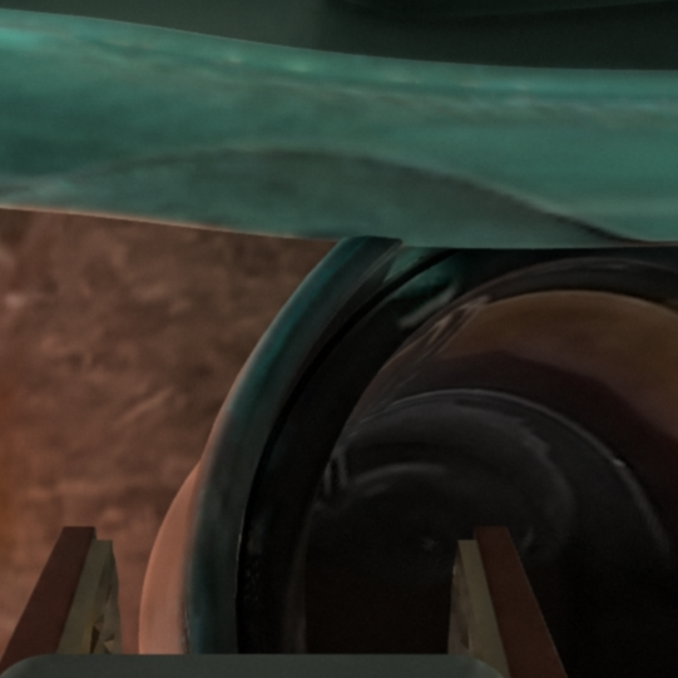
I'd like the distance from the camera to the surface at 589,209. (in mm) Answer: approx. 122 mm
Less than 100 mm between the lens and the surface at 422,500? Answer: no
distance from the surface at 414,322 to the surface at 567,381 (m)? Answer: approx. 0.051 m
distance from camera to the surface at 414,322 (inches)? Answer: approx. 5.1 in
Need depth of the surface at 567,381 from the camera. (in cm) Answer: approx. 17.3 cm
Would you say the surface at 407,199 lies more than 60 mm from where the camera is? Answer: yes
